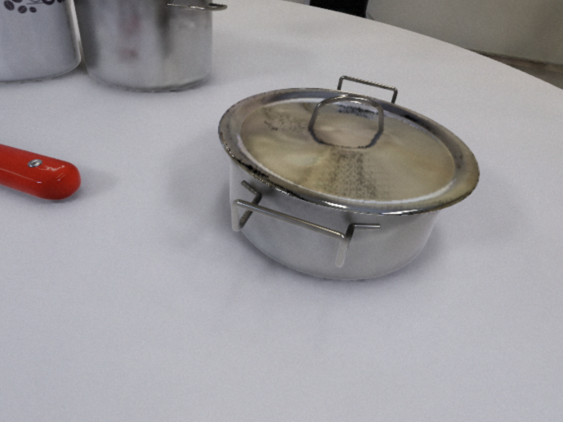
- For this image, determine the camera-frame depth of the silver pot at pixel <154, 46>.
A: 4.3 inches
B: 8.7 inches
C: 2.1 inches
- B: 8.7 inches
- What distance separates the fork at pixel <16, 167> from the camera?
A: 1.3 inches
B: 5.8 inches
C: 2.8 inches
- B: 5.8 inches
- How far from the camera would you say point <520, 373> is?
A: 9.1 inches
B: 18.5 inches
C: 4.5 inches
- C: 4.5 inches
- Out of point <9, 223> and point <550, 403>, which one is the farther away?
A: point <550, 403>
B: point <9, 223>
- B: point <9, 223>
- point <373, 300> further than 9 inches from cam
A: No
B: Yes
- A: No
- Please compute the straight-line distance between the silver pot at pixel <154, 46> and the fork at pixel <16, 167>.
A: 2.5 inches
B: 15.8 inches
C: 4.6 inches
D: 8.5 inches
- C: 4.6 inches
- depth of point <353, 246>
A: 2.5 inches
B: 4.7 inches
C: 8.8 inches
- B: 4.7 inches
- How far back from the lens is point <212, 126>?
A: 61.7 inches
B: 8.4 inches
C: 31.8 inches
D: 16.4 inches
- B: 8.4 inches
